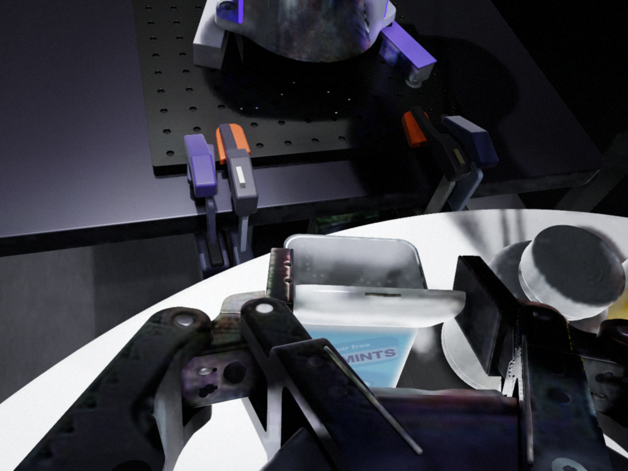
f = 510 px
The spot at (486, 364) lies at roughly 14.1cm from the camera.
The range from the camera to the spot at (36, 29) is 50.4cm.
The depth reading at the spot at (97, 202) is 40.4cm.
